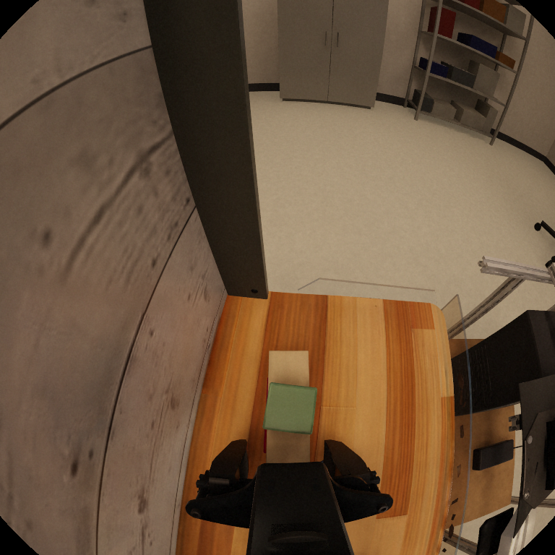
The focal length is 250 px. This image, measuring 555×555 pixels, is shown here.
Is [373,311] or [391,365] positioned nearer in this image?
[391,365]

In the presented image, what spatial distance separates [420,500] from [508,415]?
0.644 metres

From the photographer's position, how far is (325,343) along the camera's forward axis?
0.228 metres

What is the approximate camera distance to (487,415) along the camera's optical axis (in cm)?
44.4

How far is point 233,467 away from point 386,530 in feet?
0.552

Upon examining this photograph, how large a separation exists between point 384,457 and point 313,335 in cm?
13.4

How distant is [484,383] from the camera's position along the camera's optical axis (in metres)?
0.384

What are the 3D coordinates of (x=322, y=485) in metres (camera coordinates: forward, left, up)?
(0.068, -0.016, -0.075)

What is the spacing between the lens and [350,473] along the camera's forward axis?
0.325 feet

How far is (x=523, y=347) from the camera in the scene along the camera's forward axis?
292 millimetres

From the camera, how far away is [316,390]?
0.137 metres

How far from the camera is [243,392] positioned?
0.205 meters

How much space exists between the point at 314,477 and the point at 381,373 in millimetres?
158

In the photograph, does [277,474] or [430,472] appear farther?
[430,472]

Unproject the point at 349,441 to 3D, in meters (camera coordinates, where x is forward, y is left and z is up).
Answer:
(0.177, -0.061, -0.139)

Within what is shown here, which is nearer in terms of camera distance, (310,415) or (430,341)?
(310,415)

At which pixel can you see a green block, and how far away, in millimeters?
(287,413), 130 millimeters

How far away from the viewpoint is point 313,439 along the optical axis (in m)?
0.180
